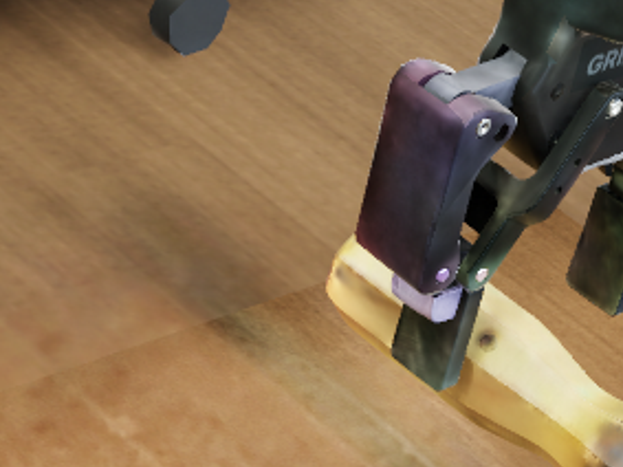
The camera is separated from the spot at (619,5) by 1.8 feet.
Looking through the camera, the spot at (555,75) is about 1.9 feet away.
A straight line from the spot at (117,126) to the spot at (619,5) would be 5.9 feet long.
